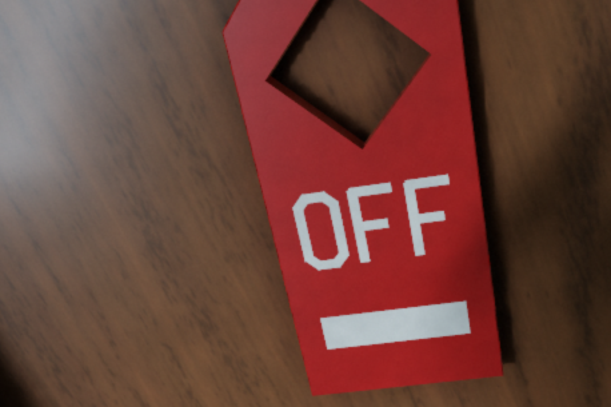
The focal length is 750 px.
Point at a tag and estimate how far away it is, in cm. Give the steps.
Position in the image: (411, 279)
Endpoints: (257, 173), (476, 146)
Size in the image = sqrt((476 - 257)**2 + (173 - 146)**2) = 221 px
Real size ~ 4.4 cm
Distance from the camera = focal length * real size / size in the image = 750 * 4.4 / 221 = 14.9 cm
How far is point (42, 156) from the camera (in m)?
0.16
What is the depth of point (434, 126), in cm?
14.5
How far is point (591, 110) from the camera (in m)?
0.15
